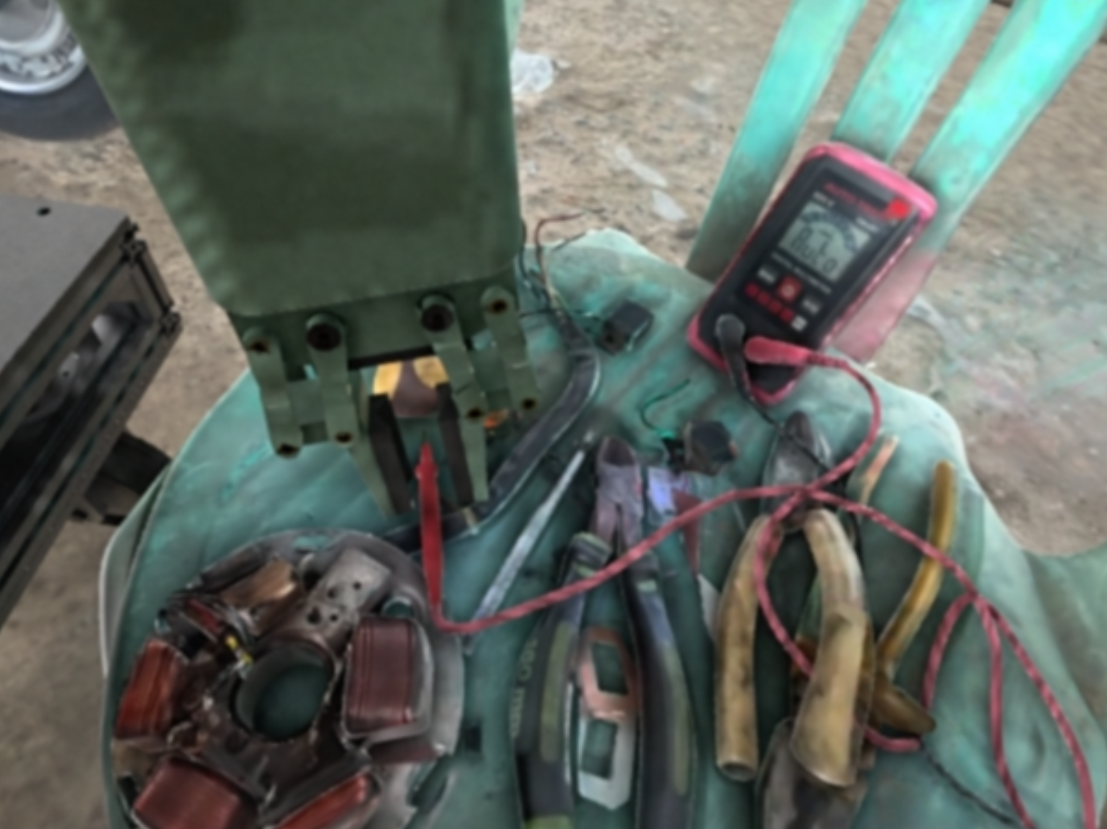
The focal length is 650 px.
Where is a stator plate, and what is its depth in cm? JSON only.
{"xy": [327, 824], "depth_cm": 18.6}
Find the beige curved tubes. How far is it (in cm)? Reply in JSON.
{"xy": [816, 740], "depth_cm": 22.5}
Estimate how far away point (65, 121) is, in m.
1.008
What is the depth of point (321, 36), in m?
0.142
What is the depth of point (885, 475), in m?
0.325
